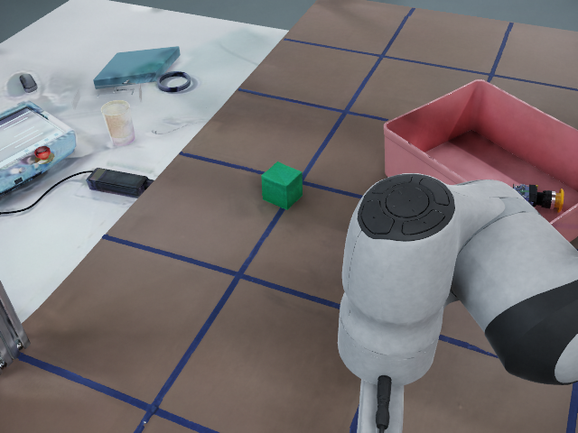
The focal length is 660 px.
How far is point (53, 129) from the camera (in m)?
1.356
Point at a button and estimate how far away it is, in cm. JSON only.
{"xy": [551, 200], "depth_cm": 103.9}
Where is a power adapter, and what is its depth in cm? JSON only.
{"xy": [136, 188], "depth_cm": 122.4}
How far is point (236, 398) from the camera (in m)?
0.826
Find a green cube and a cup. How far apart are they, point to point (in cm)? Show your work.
Green cube: at (278, 188), depth ≈ 106.9 cm
Cup: at (116, 109), depth ≈ 134.8 cm
Offset in the image plane ≈ 37.7 cm
Depth offset = 134.8 - 106.9 = 27.9 cm
Straight-line distance = √(offset in the image plane² + depth offset²) = √(37.7² + 27.9²) = 46.9 cm
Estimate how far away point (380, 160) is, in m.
1.182
